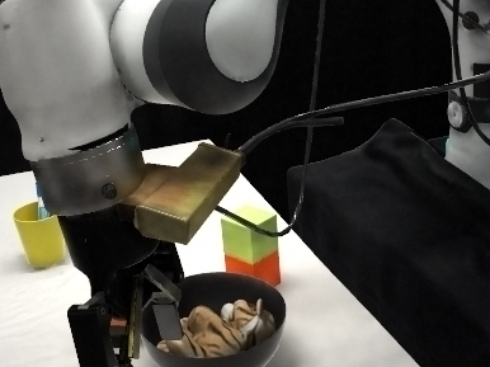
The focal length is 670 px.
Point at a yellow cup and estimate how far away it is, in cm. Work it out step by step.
Pixel: (36, 243)
Edges: (30, 203), (51, 265)
Apparent size = sqrt((51 - 30)^2 + (265 - 203)^2) = 65 px
True size: about 10.5 cm
Depth = focal length * true size / apparent size = 670 * 10.5 / 65 = 108.2 cm
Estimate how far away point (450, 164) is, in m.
0.979
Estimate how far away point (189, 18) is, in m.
0.449
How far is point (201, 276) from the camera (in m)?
0.842
